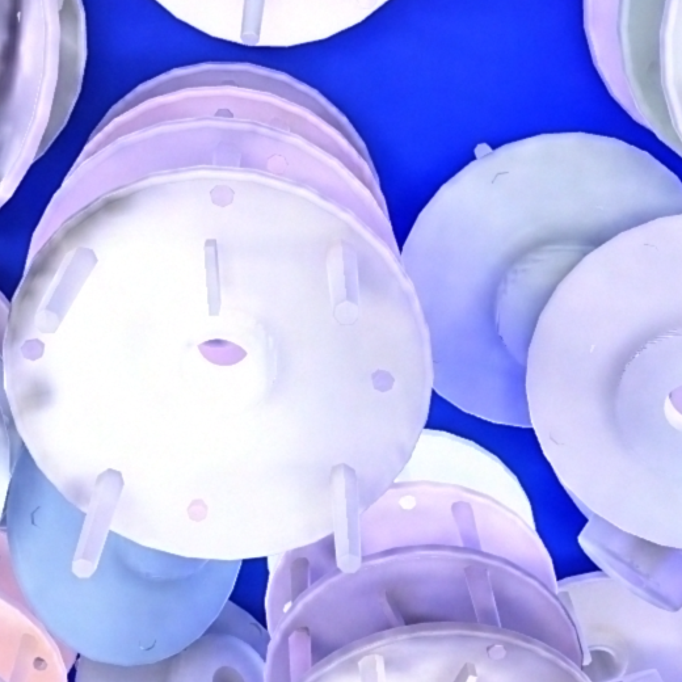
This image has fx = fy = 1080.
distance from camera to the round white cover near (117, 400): 8.7 inches
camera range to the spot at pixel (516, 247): 11.2 inches
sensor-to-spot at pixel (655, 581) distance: 11.9 inches
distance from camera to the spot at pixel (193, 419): 8.9 inches
